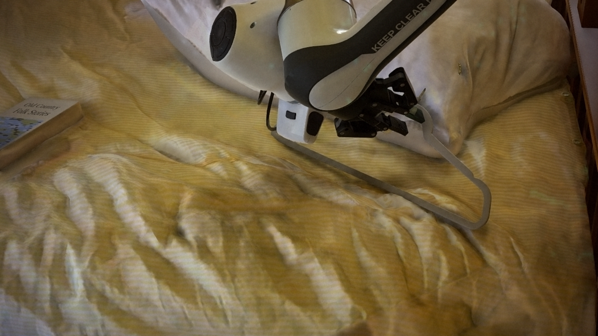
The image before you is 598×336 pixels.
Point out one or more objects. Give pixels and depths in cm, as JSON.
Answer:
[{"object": "grey coat hanger", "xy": [428, 132], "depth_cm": 146.7}, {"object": "paperback book", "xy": [36, 114], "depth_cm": 166.7}]

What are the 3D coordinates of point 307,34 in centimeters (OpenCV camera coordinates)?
(0.9, -15.1, 117.1)

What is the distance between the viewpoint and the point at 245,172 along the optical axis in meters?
1.449

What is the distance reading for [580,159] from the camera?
1.537 meters

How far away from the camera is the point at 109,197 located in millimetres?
1445

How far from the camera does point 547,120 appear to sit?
63.20 inches

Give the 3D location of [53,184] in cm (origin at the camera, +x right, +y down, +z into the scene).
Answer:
(-35.6, 2.4, 149.6)

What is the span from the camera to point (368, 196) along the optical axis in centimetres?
144.9

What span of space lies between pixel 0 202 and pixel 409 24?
677 mm

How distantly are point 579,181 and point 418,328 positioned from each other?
1.147 ft

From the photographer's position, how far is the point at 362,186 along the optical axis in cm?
146.9

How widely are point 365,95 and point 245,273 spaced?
0.280m

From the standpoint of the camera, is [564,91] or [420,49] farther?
[564,91]

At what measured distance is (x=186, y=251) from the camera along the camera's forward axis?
53.28 inches

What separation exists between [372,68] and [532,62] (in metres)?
0.547

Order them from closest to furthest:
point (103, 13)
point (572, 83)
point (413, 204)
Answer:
1. point (413, 204)
2. point (572, 83)
3. point (103, 13)

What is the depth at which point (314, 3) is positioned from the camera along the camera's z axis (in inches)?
46.93

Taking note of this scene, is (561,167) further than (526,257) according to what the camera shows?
Yes
